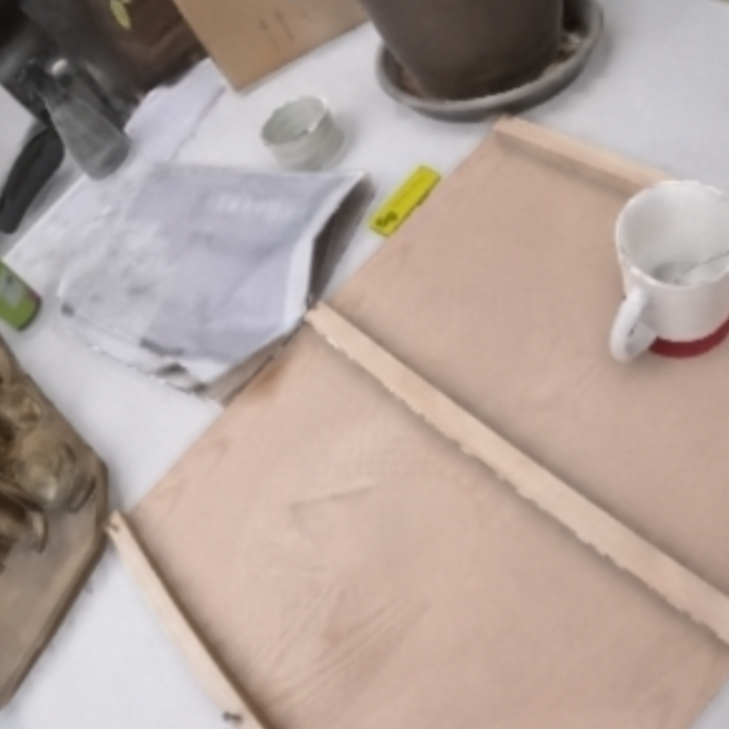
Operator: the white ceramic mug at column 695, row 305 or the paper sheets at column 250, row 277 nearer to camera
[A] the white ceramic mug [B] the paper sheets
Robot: [A] the white ceramic mug
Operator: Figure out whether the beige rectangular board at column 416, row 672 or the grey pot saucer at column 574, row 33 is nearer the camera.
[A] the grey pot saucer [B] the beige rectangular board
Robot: [B] the beige rectangular board
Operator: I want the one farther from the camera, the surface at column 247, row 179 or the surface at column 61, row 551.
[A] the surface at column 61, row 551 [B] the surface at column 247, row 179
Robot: [B] the surface at column 247, row 179
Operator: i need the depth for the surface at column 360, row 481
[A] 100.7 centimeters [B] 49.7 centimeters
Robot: [B] 49.7 centimeters
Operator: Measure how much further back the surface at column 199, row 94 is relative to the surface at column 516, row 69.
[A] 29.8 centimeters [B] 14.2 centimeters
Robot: [A] 29.8 centimeters
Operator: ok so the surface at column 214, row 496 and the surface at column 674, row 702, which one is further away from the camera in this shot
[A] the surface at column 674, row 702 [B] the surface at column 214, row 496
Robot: [B] the surface at column 214, row 496
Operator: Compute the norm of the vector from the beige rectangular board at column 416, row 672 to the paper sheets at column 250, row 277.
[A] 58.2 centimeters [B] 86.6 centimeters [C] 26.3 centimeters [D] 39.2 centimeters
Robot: [D] 39.2 centimeters
